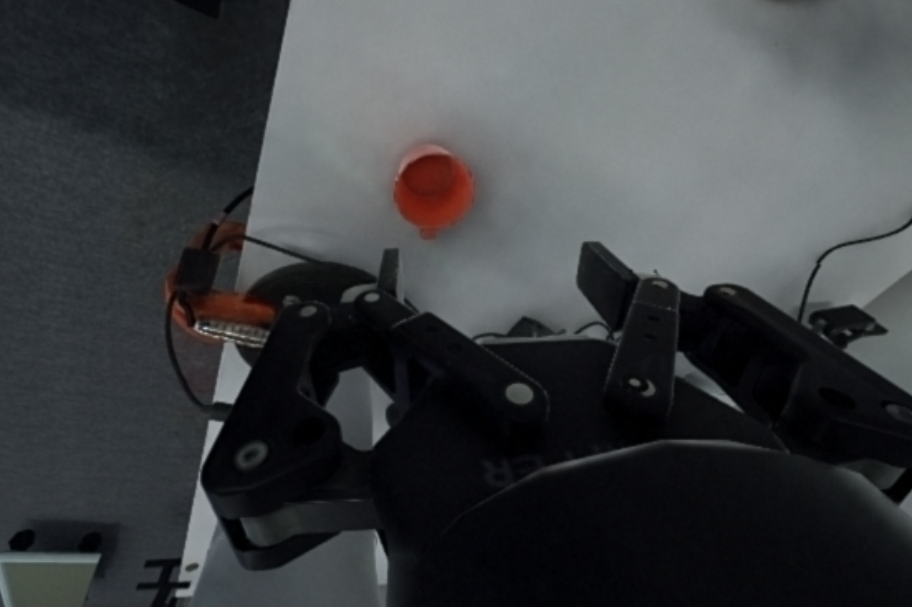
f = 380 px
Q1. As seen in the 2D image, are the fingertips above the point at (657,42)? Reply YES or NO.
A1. NO.

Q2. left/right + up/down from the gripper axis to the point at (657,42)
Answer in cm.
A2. Right by 14.8 centimeters, then up by 9.5 centimeters.

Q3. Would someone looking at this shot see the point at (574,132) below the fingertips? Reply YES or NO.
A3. NO.

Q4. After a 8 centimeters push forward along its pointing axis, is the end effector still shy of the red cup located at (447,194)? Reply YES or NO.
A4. YES.

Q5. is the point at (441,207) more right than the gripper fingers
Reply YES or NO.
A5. NO.

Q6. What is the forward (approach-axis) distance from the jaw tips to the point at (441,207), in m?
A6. 0.136 meters.

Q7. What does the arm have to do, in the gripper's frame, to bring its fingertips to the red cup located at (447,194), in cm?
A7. Left by 0.5 centimeters, then down by 1.2 centimeters, then forward by 14.5 centimeters.

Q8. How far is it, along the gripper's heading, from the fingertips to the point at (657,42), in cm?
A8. 15.2 centimeters.

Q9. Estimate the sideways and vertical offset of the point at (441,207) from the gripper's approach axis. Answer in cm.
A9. Left by 1.1 centimeters, then down by 2.0 centimeters.

